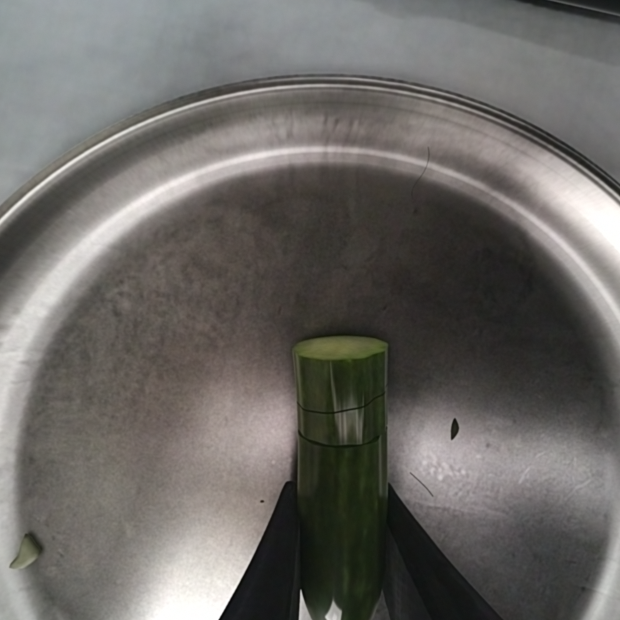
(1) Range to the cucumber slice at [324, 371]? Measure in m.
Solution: 0.056
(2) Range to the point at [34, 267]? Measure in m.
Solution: 0.072
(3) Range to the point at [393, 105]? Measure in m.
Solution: 0.068
